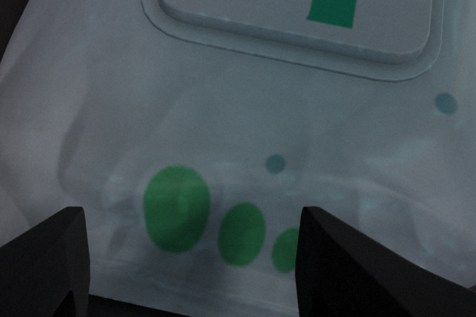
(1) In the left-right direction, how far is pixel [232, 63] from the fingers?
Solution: Right 0.3 in.
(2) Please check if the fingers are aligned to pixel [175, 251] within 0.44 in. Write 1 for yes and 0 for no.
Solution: 0
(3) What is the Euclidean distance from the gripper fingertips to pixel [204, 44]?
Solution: ~2.0 in.
